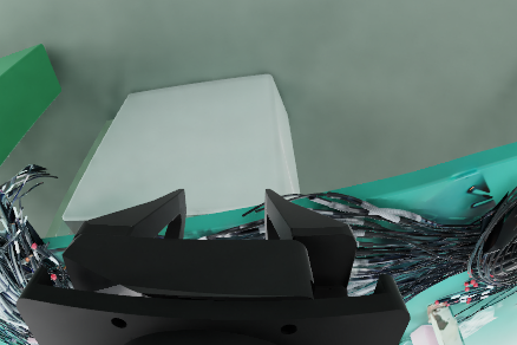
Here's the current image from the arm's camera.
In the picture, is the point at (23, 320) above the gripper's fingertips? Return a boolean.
False.
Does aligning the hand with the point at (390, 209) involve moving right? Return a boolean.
True
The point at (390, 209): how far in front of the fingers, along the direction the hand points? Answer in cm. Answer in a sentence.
To be level with the point at (390, 209), the gripper must still advance 19.2 cm.
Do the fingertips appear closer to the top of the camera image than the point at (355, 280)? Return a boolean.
True.
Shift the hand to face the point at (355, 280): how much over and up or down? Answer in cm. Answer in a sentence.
The horizontal and vertical correction to target the point at (355, 280) is 17.4 cm right and 27.4 cm down.
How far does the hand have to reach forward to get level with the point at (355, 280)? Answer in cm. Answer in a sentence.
Measured along the approach axis, the fingertips are short of the point at (355, 280) by 20.4 cm.
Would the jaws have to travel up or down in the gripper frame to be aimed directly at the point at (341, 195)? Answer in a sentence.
To aim directly at the point at (341, 195), the end effector must shift, in its own frame, down.
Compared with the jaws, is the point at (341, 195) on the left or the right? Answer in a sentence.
Aligning the TCP with the point at (341, 195) requires a shift to the right.
